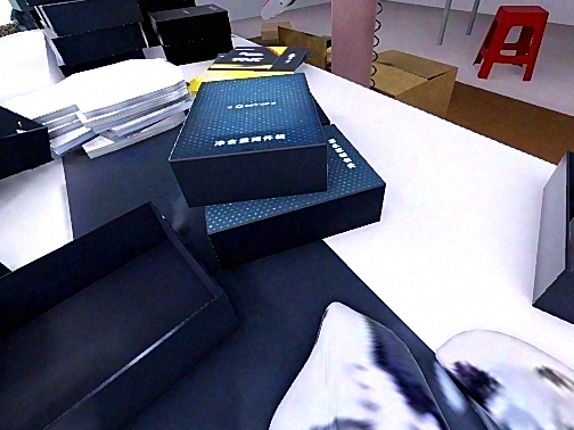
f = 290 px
- How far away does the black box located at x=260, y=153 sit from the point where this was shot? Answer in centimetres. Roughly is fine.
- 24 cm.
- How far away does the spot at pixel x=350, y=167 sit from the point where this was shot? Answer in centimetres. Roughly is fine.
- 29 cm.
- How far away does the spot at pixel x=254, y=230 sit from the point where this was shot? Answer in centimetres. Roughly is fine.
- 26 cm.
